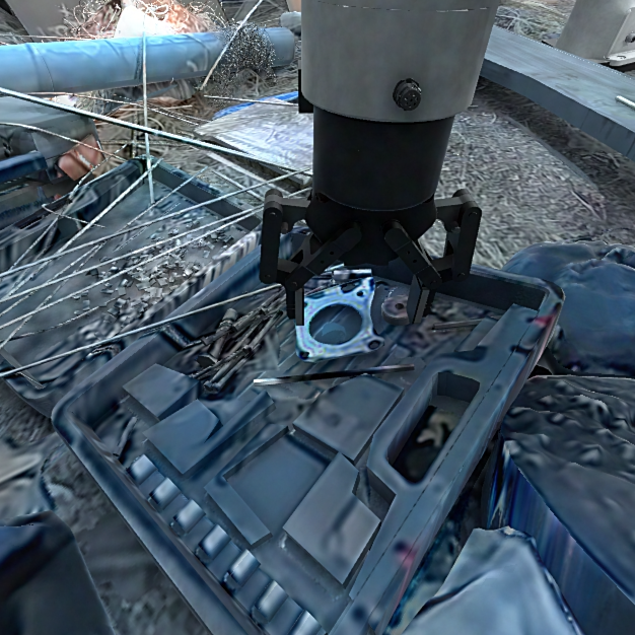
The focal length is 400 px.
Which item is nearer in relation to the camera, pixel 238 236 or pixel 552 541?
pixel 552 541

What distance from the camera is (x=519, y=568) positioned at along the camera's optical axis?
0.679ft

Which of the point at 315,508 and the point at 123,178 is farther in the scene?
the point at 123,178

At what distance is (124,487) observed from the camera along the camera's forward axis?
255 mm

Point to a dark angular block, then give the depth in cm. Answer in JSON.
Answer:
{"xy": [589, 472], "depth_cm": 21.4}

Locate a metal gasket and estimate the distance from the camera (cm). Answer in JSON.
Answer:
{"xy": [334, 296], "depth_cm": 38.5}

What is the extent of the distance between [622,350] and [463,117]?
0.572 meters

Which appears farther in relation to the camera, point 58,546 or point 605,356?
point 605,356

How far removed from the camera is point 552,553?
198 mm

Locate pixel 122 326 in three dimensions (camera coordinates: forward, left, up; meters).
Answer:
(0.402, 0.198, -0.011)

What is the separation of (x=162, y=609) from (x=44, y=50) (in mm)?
781

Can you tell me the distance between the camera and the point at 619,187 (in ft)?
1.865

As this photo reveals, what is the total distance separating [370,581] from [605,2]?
3.460 ft

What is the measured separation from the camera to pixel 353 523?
0.231m

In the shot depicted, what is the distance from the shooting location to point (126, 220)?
1.714 ft

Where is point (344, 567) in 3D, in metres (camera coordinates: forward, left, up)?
(0.215, -0.014, -0.138)

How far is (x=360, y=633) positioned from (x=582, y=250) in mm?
377

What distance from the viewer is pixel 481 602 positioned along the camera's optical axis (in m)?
0.197

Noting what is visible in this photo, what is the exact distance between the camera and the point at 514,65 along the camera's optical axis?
2.291 ft
